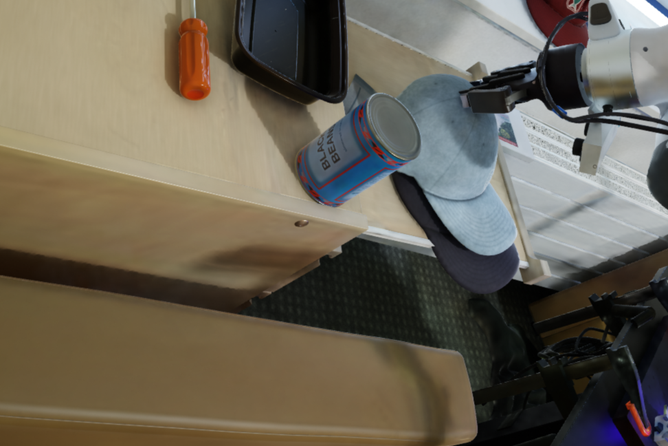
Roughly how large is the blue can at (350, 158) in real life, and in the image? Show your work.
Real size ≈ 13.5 cm
Opposite edges: (305, 193), (410, 113)
Size in the image = √((410 − 305)² + (193 − 113)²) = 132 px
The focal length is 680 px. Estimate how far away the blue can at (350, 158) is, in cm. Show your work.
Distance = focal length × real size ÷ size in the image = 680 × 13.5 ÷ 132 = 69.5 cm
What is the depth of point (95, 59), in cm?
61.4
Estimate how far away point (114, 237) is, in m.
0.671
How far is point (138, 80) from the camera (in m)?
0.636
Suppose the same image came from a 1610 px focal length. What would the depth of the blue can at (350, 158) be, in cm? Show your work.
Distance = focal length × real size ÷ size in the image = 1610 × 13.5 ÷ 132 = 164.7 cm
